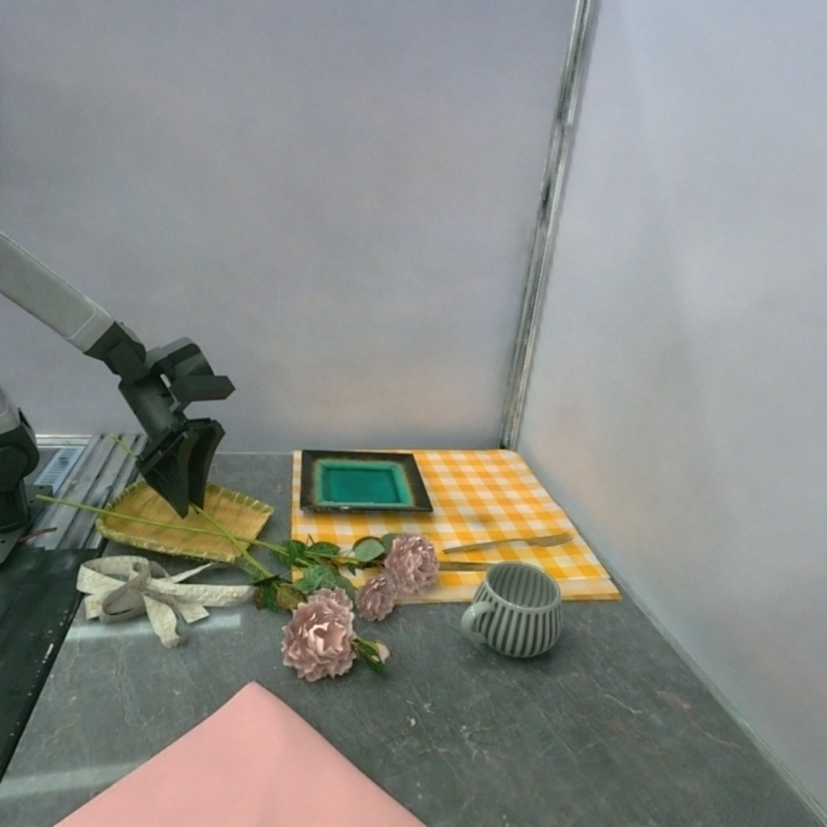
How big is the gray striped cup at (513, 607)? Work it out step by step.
Real size ≈ 10.5 cm
Edge pixels: (476, 589), (560, 631)
Size in pixels = √((560 - 476)² + (631 - 589)²) = 94 px
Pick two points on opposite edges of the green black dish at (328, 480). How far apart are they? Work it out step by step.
Real size ≈ 20.7 cm
Edge pixels: (300, 479), (423, 483)
Size in pixels = √((423 - 300)² + (483 - 479)²) = 123 px
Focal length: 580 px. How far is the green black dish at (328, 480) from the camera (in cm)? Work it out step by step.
Distance = focal length × real size / size in pixels = 580 × 20.7 / 123 = 97.6 cm
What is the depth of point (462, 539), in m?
0.883
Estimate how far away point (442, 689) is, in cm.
62.0
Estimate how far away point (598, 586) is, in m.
0.818
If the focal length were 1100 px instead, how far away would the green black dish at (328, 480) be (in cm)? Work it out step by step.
Distance = focal length × real size / size in pixels = 1100 × 20.7 / 123 = 185.1 cm
